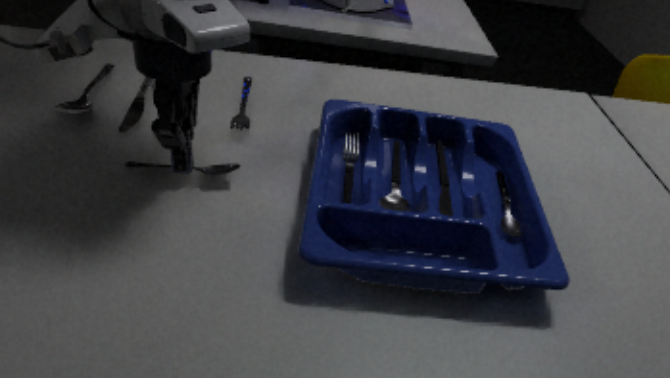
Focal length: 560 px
Query: Is it the case that the surface at (175, 139) is closer to the camera than the surface at (555, 189)?
Result: Yes.
Query: The surface at (665, 100) or the surface at (335, 227), farther from camera?
Result: surface at (665, 100)
Query: What's the depth to the blue tray at (446, 242) (centimetres)?
Result: 63.0
Query: What's the depth of the surface at (609, 240) in this frame (centimetres)?
Result: 69.3
Query: How far does the camera sit from the surface at (507, 158) (centimetres)?
Result: 78.3
Query: How far does the camera sit from the surface at (561, 233) (centimetres)?
Result: 69.6
Query: How long would a straight line from the surface at (175, 139) to the blue tray at (446, 242) be (centimetres)?
Result: 31.4
Query: What's the as-the-crow-flies distance from the surface at (507, 158) to the surface at (335, 227) (centimetres)?
Result: 30.5
